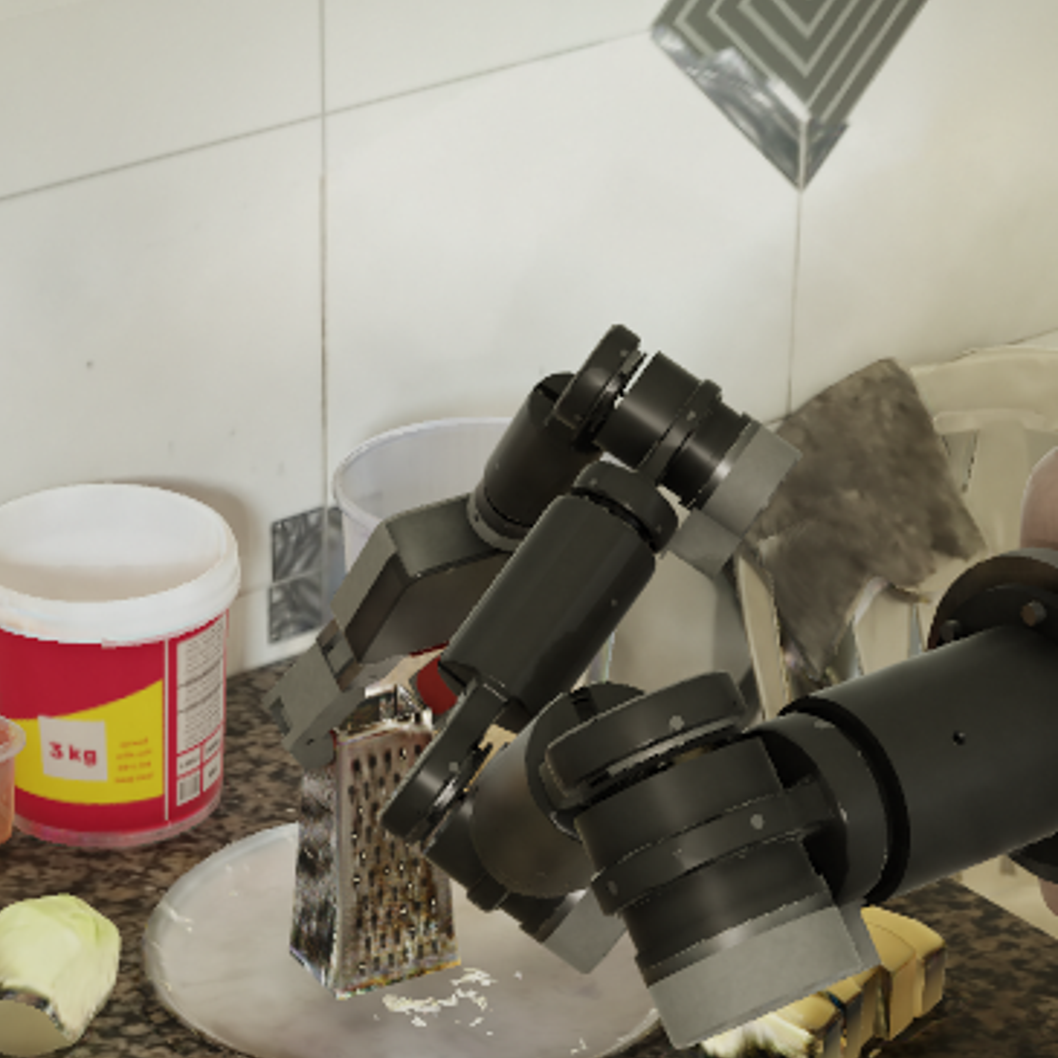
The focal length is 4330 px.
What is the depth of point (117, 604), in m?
2.768
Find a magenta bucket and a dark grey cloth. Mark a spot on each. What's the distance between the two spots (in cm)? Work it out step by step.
Magenta bucket: pixel (126, 740), depth ≈ 282.3 cm
Dark grey cloth: pixel (847, 514), depth ≈ 333.7 cm
Offset in the image plane ≈ 56.1 cm
Depth offset = 333.7 - 282.3 = 51.4 cm
Straight-line distance = √(offset in the image plane² + depth offset²) = √(56.1² + 51.4²) = 76.1 cm
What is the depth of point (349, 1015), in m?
2.666
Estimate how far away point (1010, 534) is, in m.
3.429
